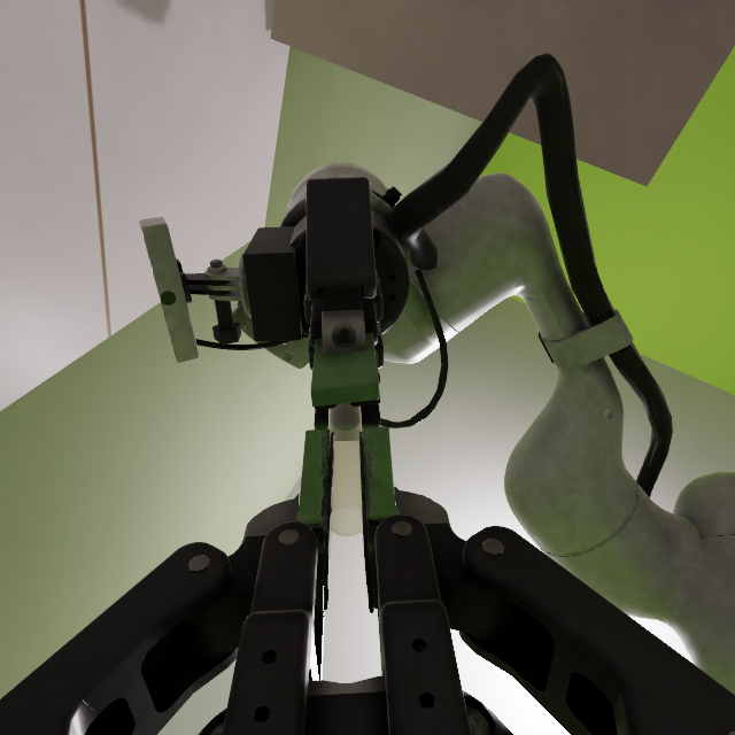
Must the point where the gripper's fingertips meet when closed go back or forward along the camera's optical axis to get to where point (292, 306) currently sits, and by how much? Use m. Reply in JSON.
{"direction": "forward", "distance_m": 0.126}

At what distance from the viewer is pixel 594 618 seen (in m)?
0.095

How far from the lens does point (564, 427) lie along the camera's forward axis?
1.484 ft

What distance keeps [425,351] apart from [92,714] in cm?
37.6

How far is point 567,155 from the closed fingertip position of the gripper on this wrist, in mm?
264

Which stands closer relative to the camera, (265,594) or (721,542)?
(265,594)

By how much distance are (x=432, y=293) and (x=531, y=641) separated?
0.318 metres

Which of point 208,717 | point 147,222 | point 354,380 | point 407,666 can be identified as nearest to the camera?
point 407,666

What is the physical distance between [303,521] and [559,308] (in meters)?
0.352

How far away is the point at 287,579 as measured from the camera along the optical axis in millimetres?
106

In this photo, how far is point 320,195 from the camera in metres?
0.224

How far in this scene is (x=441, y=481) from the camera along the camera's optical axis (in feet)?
6.494

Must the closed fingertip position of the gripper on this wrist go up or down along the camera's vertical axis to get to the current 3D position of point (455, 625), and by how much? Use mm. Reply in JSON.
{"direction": "down", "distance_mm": 28}

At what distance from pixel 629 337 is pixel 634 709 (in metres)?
0.379

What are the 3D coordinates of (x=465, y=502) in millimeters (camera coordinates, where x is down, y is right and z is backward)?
(492, 358, -1937)

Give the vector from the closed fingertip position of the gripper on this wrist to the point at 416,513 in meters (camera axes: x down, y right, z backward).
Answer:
(0.007, 0.018, 0.033)

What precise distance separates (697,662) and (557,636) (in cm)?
44.2

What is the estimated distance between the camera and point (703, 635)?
41.9cm

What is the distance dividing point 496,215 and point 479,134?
0.387 ft

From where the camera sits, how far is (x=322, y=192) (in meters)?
0.225

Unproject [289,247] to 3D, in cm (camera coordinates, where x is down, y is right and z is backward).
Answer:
(-6.4, -4.1, -28.3)

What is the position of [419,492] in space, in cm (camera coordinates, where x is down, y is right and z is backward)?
(45.0, 18.9, -191.8)

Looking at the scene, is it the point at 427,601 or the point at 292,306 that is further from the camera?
the point at 292,306

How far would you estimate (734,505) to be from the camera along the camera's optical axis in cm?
48.5

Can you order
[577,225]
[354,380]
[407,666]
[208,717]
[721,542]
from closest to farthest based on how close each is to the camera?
[407,666]
[354,380]
[577,225]
[721,542]
[208,717]

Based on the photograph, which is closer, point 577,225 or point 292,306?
point 292,306

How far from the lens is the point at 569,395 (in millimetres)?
452
